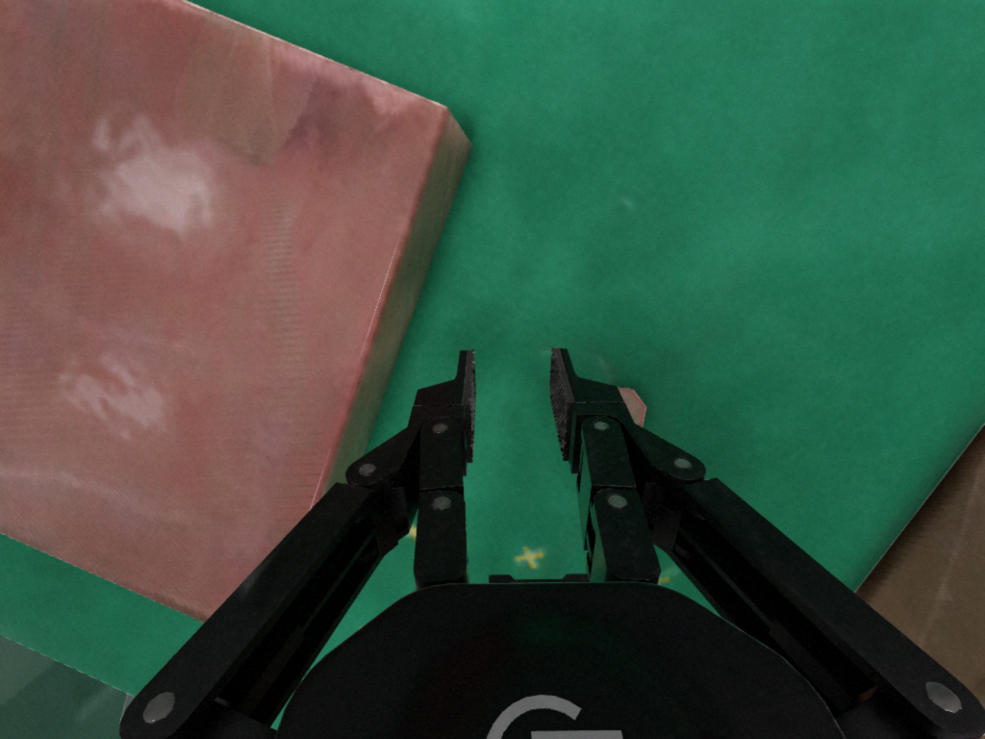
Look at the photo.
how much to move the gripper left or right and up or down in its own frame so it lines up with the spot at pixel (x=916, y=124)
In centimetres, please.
The alignment correction needed for the spot at pixel (x=916, y=124) in the gripper's frame is 15.8 cm to the right and 7.8 cm up.
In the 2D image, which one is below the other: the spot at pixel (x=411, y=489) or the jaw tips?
The spot at pixel (x=411, y=489) appears below the jaw tips in the 2D image.
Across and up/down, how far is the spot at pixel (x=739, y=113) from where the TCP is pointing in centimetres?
Shift 9.2 cm to the right and 8.2 cm up.
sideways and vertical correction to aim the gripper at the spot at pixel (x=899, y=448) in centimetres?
About 17.7 cm to the right and 5.1 cm down.
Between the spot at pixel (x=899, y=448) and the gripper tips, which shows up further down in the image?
The spot at pixel (x=899, y=448) is further down in the image.
